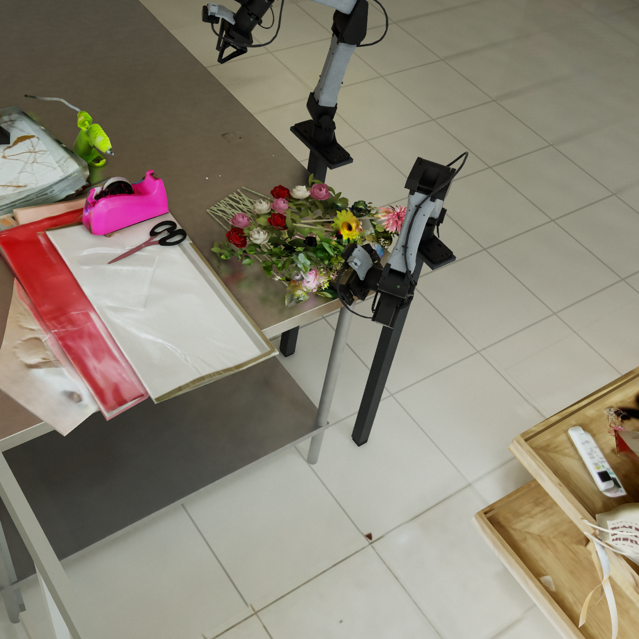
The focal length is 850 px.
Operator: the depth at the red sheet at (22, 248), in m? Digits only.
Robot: 2.0
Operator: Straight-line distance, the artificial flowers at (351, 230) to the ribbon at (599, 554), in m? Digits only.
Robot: 1.0
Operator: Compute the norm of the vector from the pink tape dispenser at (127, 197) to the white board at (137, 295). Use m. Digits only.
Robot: 0.3
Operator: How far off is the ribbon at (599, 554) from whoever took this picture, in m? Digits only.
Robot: 2.0
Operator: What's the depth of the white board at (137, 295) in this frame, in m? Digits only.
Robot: 2.0
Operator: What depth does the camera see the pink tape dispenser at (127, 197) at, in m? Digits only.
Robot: 2.1
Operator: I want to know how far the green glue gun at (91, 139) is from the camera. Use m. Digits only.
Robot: 2.2
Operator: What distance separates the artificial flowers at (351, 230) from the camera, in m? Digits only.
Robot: 2.0
